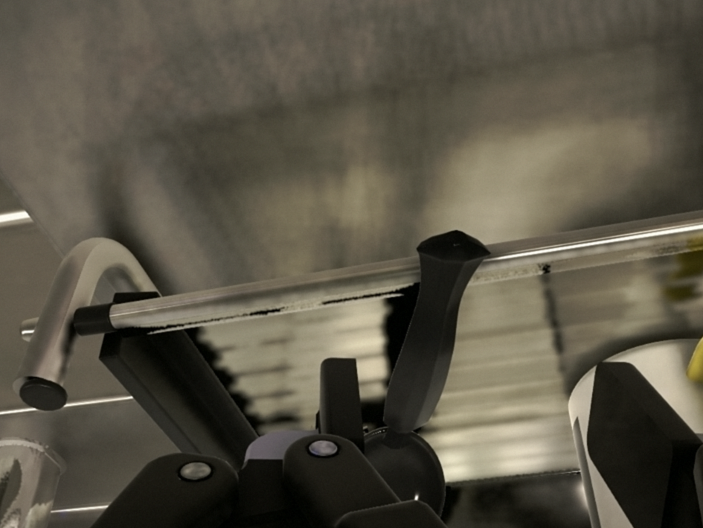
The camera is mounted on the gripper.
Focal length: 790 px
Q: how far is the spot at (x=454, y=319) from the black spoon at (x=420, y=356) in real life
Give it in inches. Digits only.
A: 0.8
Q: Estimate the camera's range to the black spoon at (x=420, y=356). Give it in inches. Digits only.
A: 11.0
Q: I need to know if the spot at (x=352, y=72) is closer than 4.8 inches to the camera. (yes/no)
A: no
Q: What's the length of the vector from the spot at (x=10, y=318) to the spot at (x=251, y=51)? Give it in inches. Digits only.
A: 12.9
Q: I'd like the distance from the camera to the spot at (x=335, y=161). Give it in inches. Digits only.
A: 12.2
